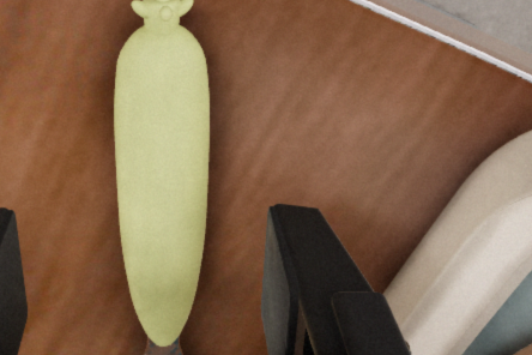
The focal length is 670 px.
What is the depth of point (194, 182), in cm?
16.2
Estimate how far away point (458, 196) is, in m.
0.18
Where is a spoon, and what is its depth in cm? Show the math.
Pixel: (150, 106)
Edges: (116, 175), (208, 175)
Apparent size = 208 - 116 = 92 px
Actual size ≈ 2.2 cm
Depth = focal length · actual size / apparent size = 670 · 2.2 / 92 = 16.0 cm
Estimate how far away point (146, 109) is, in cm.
15.1
